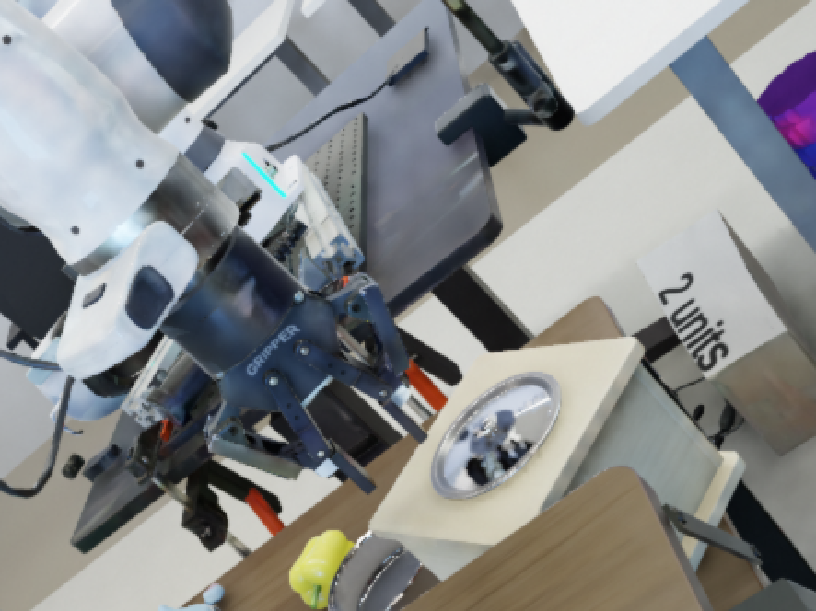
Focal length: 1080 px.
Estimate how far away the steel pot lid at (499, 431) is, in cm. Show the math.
True span ≈ 9.8 cm
Endpoints: (438, 493), (554, 377)
Span in the image = sqrt((554 - 438)^2 + (493 - 377)^2) = 164 px
Depth = focal length * true span / span in the image = 1080 * 9.8 / 164 = 64.5 cm
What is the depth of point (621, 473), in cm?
51.1
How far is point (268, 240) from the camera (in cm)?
146.7
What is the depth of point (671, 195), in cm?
239.5
